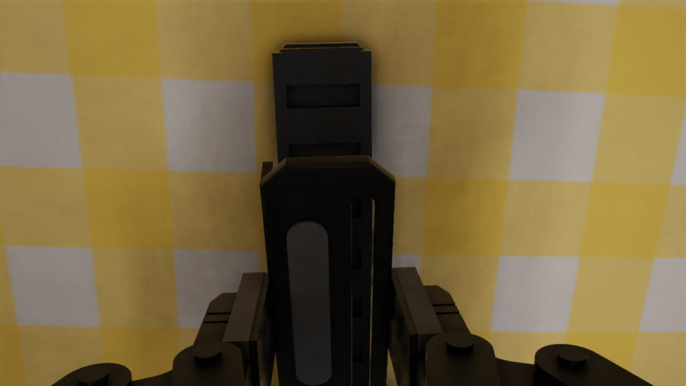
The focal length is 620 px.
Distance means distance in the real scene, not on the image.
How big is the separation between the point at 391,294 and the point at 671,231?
120 millimetres

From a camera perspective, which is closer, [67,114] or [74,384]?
[74,384]

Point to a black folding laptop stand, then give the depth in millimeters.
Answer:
(329, 140), 187 millimeters

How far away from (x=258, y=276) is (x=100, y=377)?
0.165ft

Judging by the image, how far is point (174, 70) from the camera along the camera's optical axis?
0.19 meters

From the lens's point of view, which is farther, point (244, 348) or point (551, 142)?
point (551, 142)

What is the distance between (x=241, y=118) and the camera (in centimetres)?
19.2

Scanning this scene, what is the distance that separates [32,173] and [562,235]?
17.3 cm

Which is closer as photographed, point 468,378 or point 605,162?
point 468,378

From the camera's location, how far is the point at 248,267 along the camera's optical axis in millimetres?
208

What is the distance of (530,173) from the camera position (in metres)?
0.20

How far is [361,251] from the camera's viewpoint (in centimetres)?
20.0

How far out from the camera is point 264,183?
129 millimetres

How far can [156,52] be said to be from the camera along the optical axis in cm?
18.5

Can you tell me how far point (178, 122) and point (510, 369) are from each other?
0.411ft

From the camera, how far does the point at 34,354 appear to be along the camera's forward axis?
0.21 m

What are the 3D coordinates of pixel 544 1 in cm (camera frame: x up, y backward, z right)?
(5.7, -18.5, 6.0)

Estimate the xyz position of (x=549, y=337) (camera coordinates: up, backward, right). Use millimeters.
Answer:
(-52, -222, 74)
